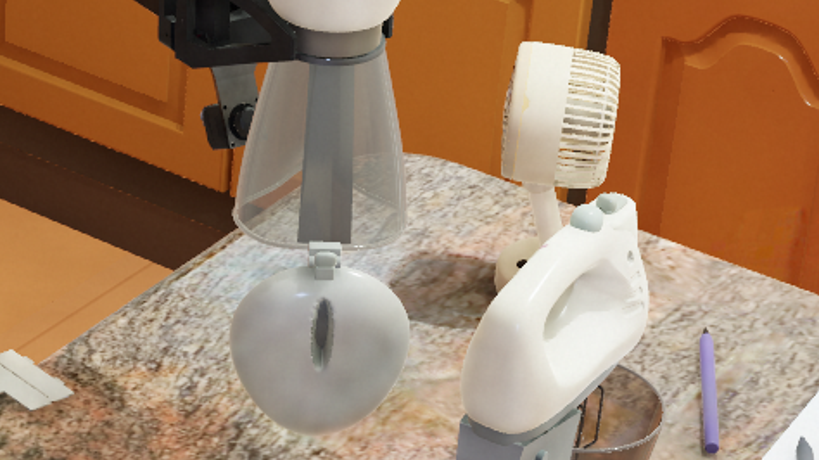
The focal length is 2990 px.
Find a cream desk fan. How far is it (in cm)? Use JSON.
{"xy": [557, 104], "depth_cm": 176.2}
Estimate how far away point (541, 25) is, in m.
3.147
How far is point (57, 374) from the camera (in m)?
1.721
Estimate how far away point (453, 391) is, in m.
1.738
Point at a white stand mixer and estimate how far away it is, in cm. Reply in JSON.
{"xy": [512, 384], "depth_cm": 146.7}
